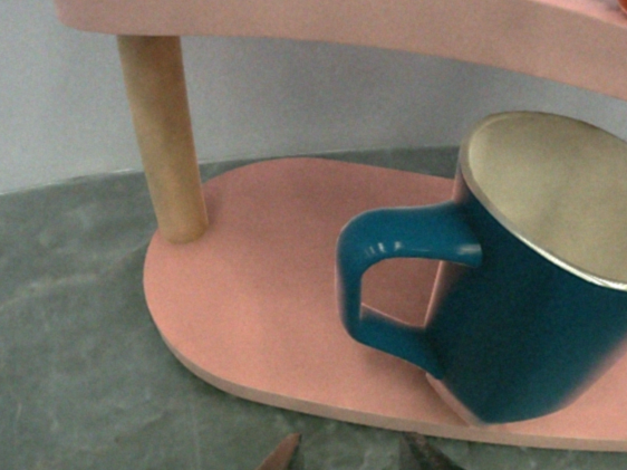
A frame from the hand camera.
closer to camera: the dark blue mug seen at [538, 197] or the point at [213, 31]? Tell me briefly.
Going with the point at [213, 31].
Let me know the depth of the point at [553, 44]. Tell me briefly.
Close to 0.067 m.
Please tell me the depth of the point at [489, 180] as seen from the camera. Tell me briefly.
Looks like 0.156 m.
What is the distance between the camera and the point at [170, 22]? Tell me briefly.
Roughly 0.083 m from the viewpoint.
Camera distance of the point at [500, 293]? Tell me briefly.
Approximately 0.110 m.
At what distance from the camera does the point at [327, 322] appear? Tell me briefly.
Somewhere near 0.215 m.
